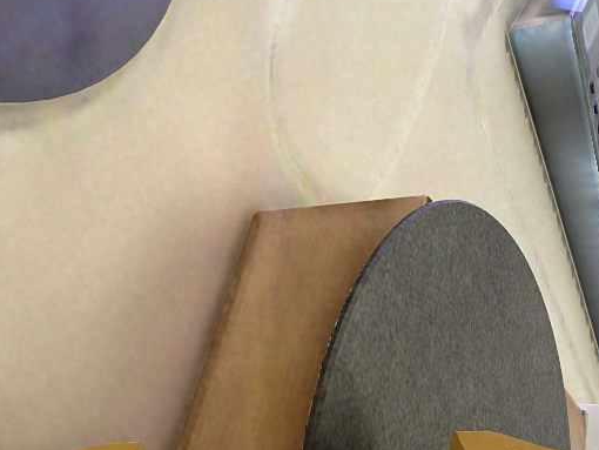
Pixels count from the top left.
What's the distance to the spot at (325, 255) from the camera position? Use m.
0.135

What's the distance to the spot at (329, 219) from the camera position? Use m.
0.139

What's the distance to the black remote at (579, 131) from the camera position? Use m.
0.276

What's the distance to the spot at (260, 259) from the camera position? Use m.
0.143

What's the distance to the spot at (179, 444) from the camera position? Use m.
0.130

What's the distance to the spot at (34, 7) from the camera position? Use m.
0.106

